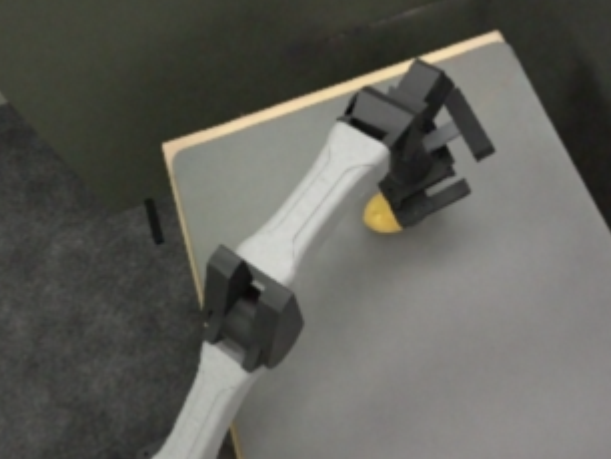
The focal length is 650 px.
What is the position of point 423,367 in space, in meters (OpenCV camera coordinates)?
(0.163, 0.191, 0.907)

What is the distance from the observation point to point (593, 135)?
4.272ft

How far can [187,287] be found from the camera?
72.09 inches

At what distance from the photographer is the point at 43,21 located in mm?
1232

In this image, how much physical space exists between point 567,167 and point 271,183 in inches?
17.80

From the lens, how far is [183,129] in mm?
1677

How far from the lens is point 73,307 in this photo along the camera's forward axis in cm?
184.7

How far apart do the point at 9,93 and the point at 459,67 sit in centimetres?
92.6

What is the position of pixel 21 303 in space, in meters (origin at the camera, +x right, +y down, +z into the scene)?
(-0.824, 0.214, 1.869)

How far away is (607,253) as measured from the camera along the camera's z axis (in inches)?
36.98

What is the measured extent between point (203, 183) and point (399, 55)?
0.840 metres

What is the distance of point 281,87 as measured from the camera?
64.99 inches

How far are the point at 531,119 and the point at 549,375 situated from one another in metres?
0.398

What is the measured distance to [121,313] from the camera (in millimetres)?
1823

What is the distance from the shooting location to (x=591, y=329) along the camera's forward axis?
2.958 ft

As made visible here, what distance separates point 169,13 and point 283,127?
429 millimetres

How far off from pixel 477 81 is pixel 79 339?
50.96 inches

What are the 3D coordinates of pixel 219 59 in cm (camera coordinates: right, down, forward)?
(-19.6, -38.7, 148.5)
